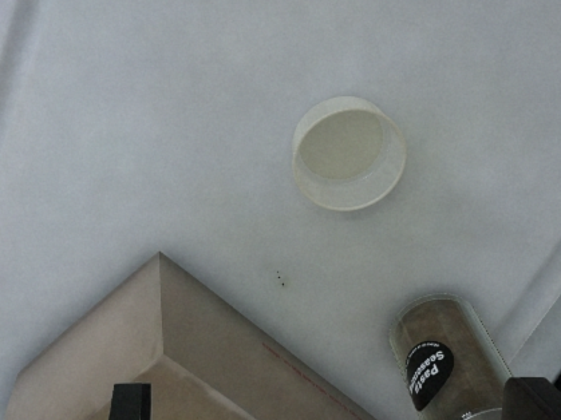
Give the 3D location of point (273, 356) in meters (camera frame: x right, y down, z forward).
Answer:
(-0.003, 0.067, 0.385)

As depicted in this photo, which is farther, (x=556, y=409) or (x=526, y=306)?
(x=526, y=306)

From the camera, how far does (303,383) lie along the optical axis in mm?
391

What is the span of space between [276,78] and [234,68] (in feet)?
0.056

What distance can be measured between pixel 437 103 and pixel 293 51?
0.064 meters

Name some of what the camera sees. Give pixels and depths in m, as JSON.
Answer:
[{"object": "spice jar", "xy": [438, 335], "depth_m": 0.371}, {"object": "small translucent lid", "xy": [356, 146], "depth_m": 0.358}]

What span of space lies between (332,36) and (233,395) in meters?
0.144

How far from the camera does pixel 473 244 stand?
38.9 cm

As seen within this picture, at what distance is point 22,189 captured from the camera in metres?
0.348

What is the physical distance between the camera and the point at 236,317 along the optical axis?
15.09 inches

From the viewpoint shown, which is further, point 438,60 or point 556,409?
point 438,60

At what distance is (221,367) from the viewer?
333mm

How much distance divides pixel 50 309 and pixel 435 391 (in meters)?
0.173

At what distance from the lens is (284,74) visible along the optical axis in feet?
1.113

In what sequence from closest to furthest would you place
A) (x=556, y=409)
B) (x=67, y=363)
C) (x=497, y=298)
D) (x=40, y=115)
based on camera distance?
(x=556, y=409) < (x=40, y=115) < (x=67, y=363) < (x=497, y=298)

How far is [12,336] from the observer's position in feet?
1.258

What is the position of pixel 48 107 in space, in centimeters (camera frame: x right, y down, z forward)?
(-9.2, -4.1, 33.3)

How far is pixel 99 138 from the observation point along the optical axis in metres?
0.342
